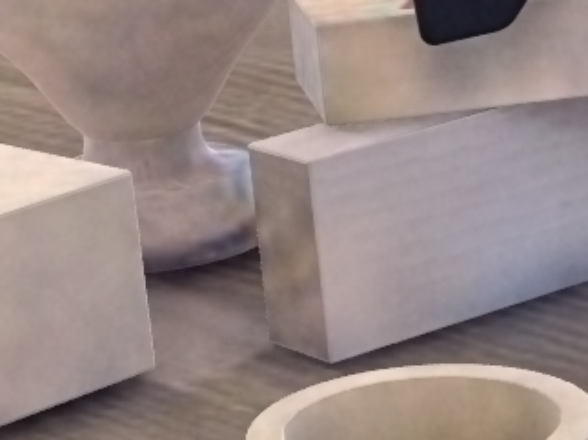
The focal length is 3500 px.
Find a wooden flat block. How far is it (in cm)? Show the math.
Pixel: (406, 226)
Edges: (445, 113), (468, 319)
Span in pixels = sqrt((468 - 445)**2 + (319 - 113)**2) = 207 px
Physical span ~ 3.0 cm
Depth = focal length * physical span / span in pixels = 3500 * 3.0 / 207 = 50.7 cm
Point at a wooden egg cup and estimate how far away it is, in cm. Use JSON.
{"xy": [172, 31], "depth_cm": 52.2}
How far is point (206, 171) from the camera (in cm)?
54.3
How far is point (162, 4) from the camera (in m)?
0.520
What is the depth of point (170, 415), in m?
0.472
